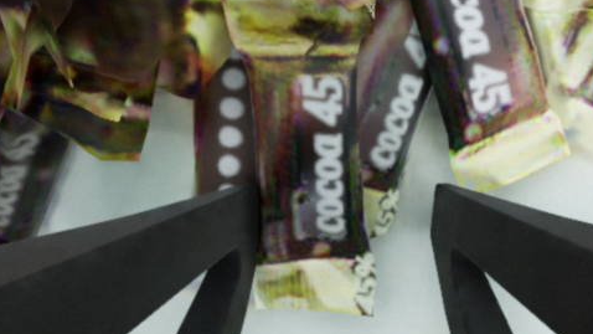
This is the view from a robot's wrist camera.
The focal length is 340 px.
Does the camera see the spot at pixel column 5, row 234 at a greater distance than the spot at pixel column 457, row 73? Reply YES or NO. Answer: YES
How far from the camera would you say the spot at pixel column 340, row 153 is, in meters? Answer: 0.066 m
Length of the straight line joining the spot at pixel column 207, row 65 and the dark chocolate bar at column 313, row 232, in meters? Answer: 0.041 m
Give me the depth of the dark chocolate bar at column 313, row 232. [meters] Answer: 0.072 m
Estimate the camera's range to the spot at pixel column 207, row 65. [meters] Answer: 0.073 m
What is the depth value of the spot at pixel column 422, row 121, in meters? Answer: 0.075 m
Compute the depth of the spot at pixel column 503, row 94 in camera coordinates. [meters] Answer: 0.059 m
